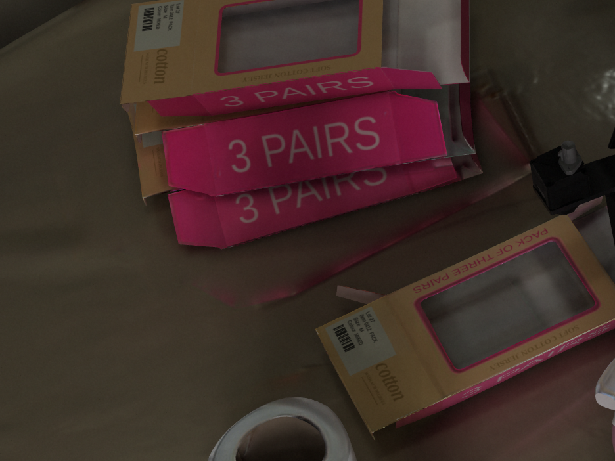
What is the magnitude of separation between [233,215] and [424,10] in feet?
0.591

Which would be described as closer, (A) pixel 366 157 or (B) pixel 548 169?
(B) pixel 548 169

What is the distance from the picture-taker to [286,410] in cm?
144.7

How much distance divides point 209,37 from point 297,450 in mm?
408

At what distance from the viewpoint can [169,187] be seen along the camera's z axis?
1.822m

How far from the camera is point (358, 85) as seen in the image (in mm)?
1769

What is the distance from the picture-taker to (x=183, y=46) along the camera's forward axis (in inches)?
70.64

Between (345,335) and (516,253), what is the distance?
0.114 m

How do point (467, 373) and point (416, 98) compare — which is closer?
point (467, 373)

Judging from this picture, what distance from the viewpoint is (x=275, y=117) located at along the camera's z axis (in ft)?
5.890

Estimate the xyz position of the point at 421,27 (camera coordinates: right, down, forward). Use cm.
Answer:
(7.3, -13.0, 181.6)

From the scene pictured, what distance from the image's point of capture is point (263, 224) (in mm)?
1809

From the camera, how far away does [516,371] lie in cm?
166.3

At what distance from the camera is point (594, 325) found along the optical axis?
164.3cm

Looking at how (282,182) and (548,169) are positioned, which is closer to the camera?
(548,169)

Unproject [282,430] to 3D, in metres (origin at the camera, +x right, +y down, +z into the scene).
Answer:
(-0.013, 0.102, 1.454)

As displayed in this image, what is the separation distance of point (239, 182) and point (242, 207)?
1.7cm
